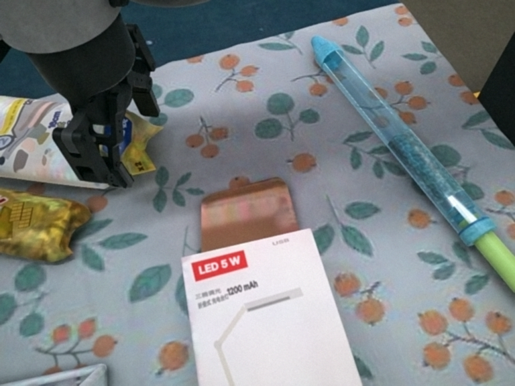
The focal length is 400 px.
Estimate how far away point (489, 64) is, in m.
1.43
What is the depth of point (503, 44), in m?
1.48
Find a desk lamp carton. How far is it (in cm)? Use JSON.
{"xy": [265, 324], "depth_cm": 27.1}
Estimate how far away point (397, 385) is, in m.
0.32
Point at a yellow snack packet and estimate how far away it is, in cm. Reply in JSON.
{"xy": [39, 232], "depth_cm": 38.4}
